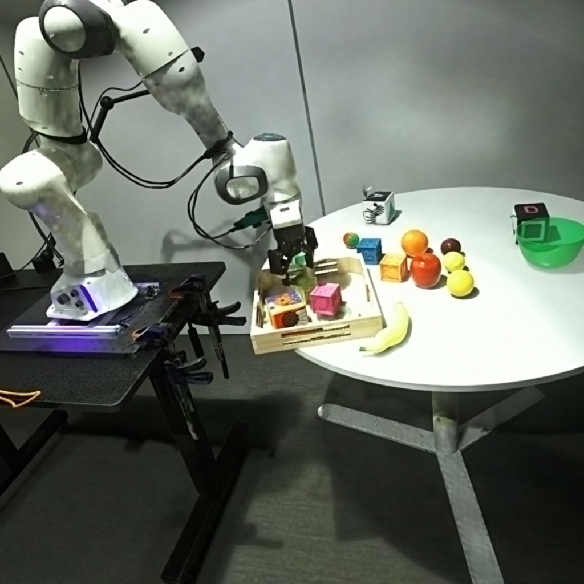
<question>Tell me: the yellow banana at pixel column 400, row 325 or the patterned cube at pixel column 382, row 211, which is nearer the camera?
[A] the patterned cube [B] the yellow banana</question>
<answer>B</answer>
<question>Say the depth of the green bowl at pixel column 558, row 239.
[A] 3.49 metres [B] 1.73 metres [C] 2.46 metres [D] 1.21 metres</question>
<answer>D</answer>
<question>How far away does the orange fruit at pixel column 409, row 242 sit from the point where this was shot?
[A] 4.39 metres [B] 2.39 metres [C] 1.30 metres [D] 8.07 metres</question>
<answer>C</answer>
